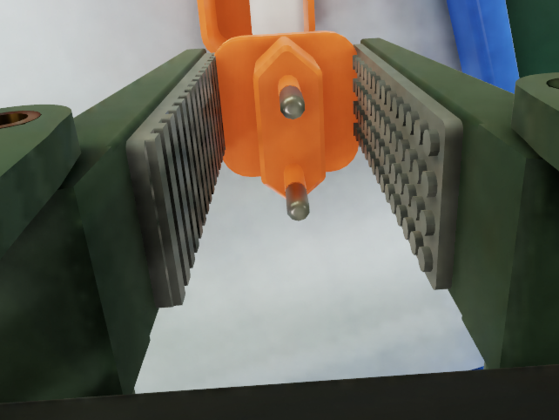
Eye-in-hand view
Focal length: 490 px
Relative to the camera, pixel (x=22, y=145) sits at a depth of 3.5 cm.
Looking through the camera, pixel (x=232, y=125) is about 11.3 cm away.
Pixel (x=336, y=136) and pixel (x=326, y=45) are 2.1 cm apart.
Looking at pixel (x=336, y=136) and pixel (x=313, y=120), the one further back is pixel (x=336, y=136).
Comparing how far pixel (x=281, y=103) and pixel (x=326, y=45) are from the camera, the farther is pixel (x=326, y=45).
